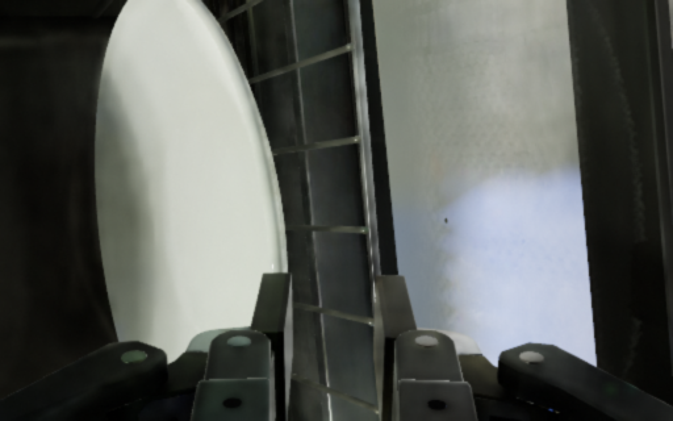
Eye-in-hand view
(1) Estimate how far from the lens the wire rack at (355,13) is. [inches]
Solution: ~8.0 in
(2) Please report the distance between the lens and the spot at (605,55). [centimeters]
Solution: ~15.6 cm
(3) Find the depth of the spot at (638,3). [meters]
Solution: ~0.145 m
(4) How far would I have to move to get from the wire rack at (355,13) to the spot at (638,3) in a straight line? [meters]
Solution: ~0.078 m
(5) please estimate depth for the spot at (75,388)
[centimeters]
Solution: ~12.6 cm
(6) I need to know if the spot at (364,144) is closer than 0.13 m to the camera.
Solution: nope
